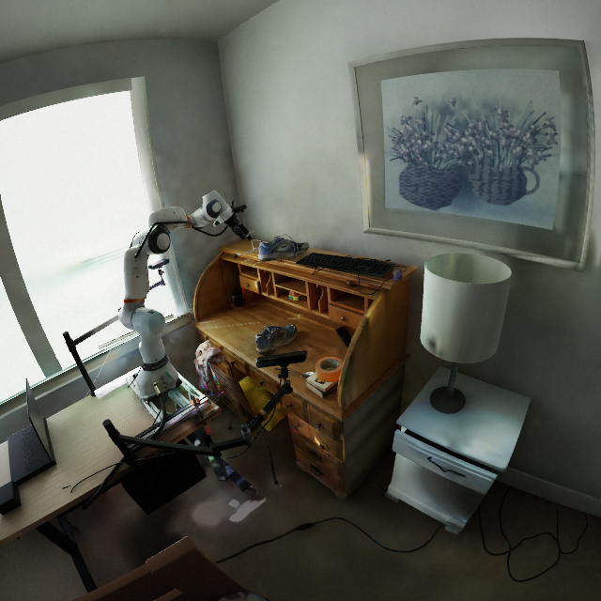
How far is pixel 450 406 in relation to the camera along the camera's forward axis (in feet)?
3.682

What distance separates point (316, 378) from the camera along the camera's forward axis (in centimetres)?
126.7

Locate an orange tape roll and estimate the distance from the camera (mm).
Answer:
(322, 365), 1303 mm

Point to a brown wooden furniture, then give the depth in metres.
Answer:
(274, 268), 1.605 metres

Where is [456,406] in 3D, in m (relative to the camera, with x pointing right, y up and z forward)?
(0.641, -0.433, 1.116)

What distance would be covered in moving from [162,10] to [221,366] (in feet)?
6.951

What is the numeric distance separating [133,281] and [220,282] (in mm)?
920

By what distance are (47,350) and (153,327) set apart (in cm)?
89.0

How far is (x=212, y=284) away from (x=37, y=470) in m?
1.509

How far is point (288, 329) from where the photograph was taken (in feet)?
5.416

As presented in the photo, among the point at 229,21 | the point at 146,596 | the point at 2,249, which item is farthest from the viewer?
the point at 229,21

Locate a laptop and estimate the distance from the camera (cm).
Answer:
(37, 453), 89.5 cm

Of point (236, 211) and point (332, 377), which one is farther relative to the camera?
point (236, 211)

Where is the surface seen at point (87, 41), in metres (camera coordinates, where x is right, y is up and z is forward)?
(-1.164, 1.416, 0.988)

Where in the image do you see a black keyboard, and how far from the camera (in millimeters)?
(319, 260), 1405 millimeters

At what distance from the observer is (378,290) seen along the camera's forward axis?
1.188 m

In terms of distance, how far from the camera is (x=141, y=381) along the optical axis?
1.229 meters

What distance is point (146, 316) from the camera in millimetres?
1129

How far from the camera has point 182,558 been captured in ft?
1.598

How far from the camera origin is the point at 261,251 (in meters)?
1.533

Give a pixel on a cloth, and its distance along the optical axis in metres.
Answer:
[208,380], 1.452 metres

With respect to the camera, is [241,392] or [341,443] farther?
[241,392]
